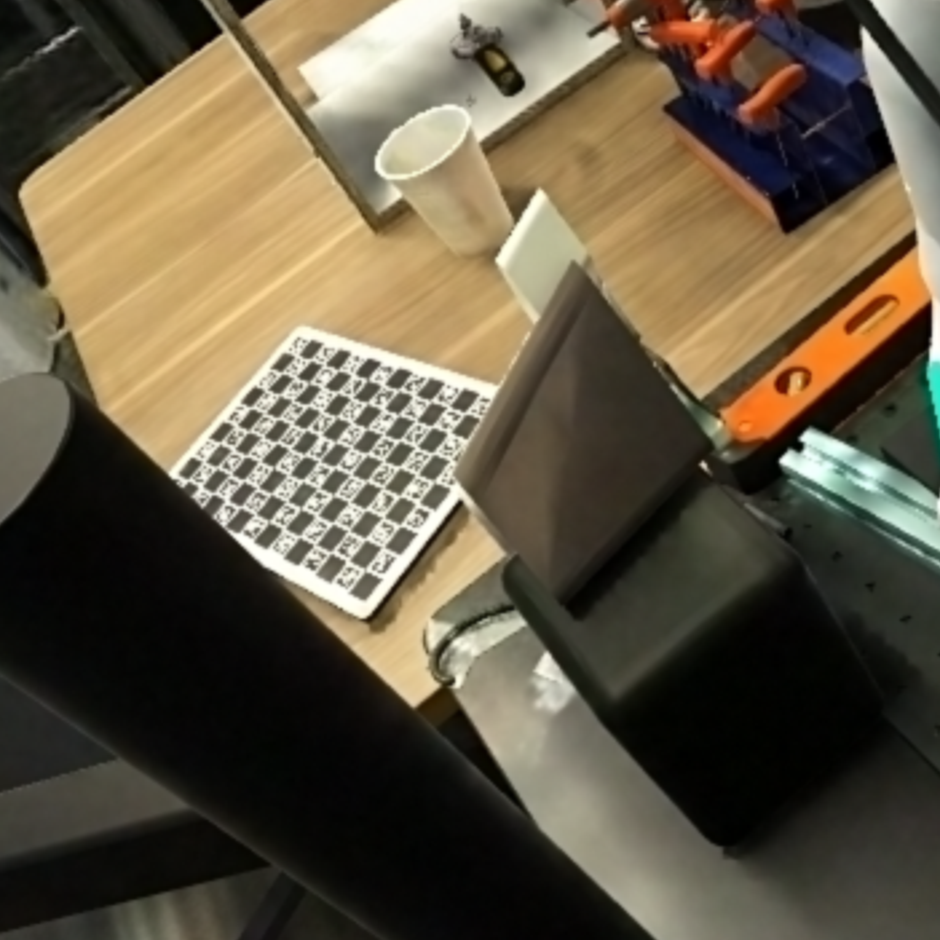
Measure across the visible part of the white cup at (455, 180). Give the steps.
Actual size ≈ 7.4 cm
Opposite edges: (420, 214), (484, 153)
Size in the image = √((484 - 420)² + (214 - 153)²) = 88 px
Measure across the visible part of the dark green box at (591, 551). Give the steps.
Actual size ≈ 9.7 cm
Opposite edges: (516, 607), (704, 469)
Size in the image = √((704 - 516)² + (607 - 469)²) = 233 px
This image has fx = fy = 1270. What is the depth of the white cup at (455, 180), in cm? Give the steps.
Distance = focal length · actual size / size in the image = 1270 · 7.4 / 88 = 106.8 cm
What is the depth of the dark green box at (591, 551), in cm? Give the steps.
Distance = focal length · actual size / size in the image = 1270 · 9.7 / 233 = 52.9 cm
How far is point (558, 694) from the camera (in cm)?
64.2
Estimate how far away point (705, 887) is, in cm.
54.2
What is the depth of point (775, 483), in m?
0.65
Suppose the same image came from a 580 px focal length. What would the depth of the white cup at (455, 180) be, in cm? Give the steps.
Distance = focal length · actual size / size in the image = 580 · 7.4 / 88 = 48.8 cm
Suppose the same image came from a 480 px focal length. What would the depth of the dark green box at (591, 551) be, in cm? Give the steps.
Distance = focal length · actual size / size in the image = 480 · 9.7 / 233 = 20.0 cm
